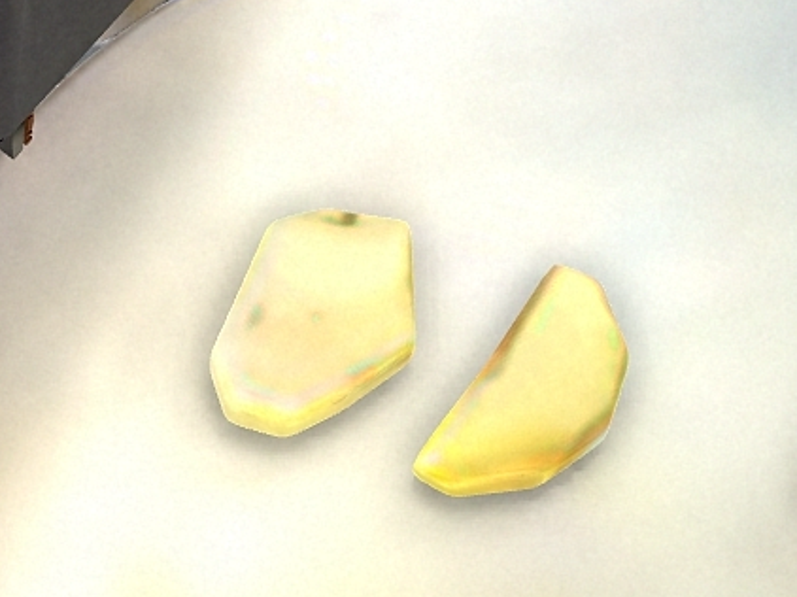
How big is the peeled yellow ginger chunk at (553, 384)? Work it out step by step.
True size: about 6.3 cm
Edges: (477, 494), (609, 306)
Size in the image = sqrt((609 - 477)^2 + (494 - 306)^2) = 230 px
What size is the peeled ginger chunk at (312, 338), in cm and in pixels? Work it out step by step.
True size: about 5.9 cm
Edges: (312, 210), (312, 425)
Size in the image = 425 - 210 = 215 px
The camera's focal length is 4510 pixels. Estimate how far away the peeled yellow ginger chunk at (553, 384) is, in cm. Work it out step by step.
Depth = focal length * true size / size in the image = 4510 * 6.3 / 230 = 123.5 cm
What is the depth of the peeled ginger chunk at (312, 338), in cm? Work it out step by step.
Depth = focal length * true size / size in the image = 4510 * 5.9 / 215 = 123.8 cm
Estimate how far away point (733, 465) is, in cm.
119.1
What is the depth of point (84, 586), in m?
1.181
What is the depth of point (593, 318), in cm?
119.0
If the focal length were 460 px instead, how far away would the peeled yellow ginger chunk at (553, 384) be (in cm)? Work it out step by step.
Depth = focal length * true size / size in the image = 460 * 6.3 / 230 = 12.6 cm
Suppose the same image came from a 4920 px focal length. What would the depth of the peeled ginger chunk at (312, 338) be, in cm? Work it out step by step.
Depth = focal length * true size / size in the image = 4920 * 5.9 / 215 = 135.0 cm
